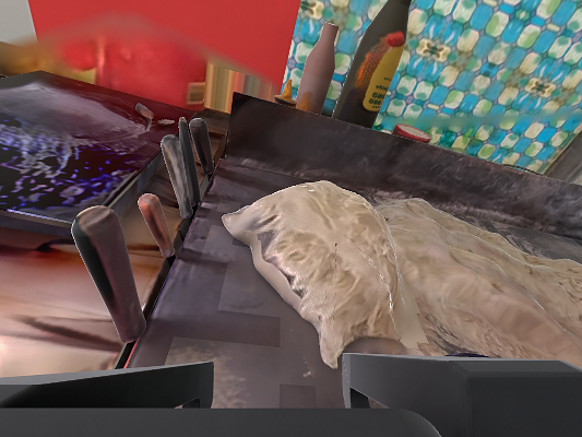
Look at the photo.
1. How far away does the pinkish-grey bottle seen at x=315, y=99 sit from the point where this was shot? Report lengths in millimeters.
Its depth is about 554 mm.
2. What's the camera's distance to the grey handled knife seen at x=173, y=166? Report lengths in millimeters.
Depth: 340 mm.
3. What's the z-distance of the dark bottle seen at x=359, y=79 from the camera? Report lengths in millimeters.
Depth: 458 mm.
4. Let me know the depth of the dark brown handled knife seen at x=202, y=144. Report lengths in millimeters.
Looks like 433 mm.
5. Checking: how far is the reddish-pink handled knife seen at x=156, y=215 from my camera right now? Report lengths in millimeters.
277 mm from the camera.
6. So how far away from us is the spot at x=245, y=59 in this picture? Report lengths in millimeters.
It's roughly 575 mm from the lens.
